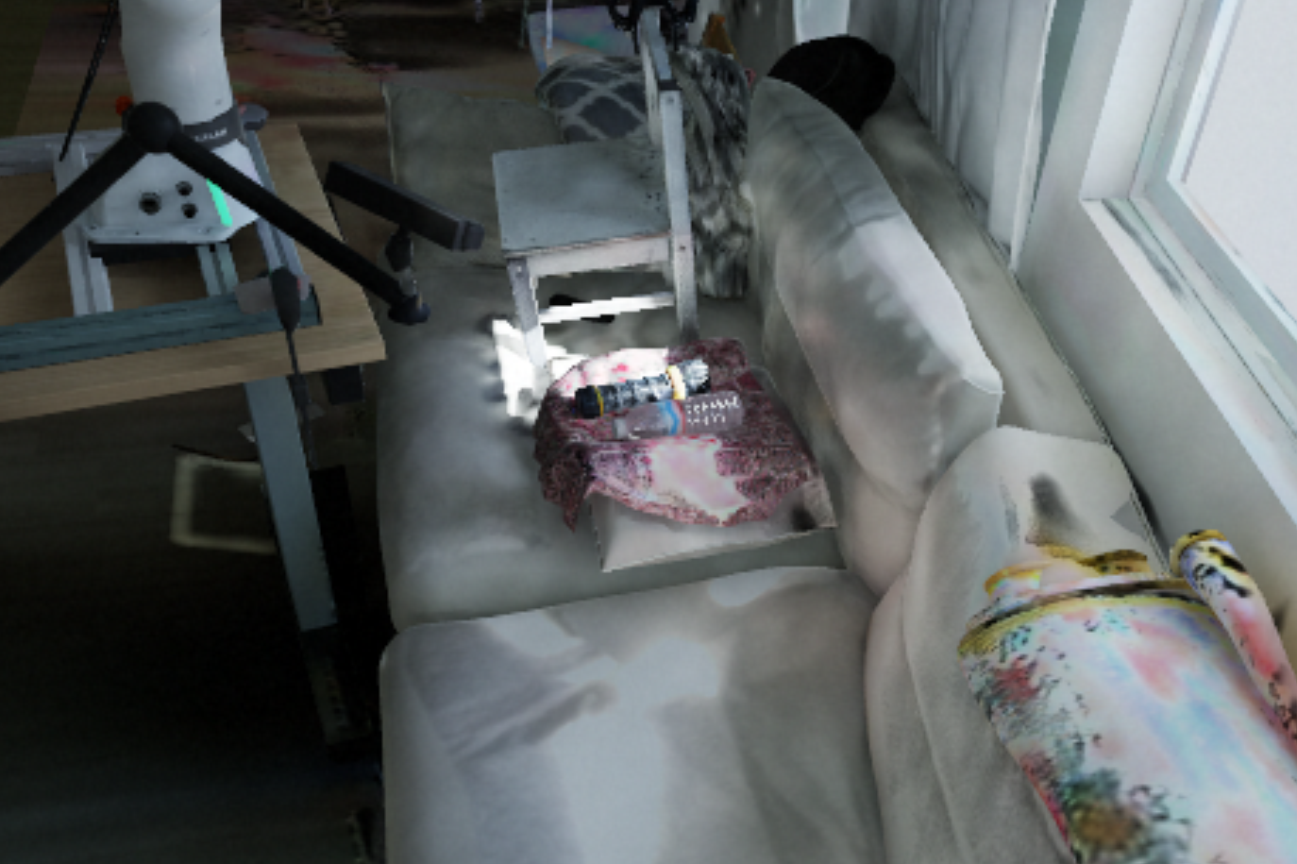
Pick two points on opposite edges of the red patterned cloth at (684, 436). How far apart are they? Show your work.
True span: about 37.6 cm
Edges: (533, 457), (784, 423)
Apparent span = sqrt((784 - 533)^2 + (457 - 423)^2) = 253 px
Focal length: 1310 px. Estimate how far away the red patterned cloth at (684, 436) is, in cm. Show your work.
Depth = focal length * true span / apparent span = 1310 * 37.6 / 253 = 194.7 cm
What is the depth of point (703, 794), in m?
1.617
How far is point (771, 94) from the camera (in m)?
2.257
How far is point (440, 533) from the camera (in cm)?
186.4
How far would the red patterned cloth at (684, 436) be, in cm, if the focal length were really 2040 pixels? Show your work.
Depth = focal length * true span / apparent span = 2040 * 37.6 / 253 = 303.2 cm
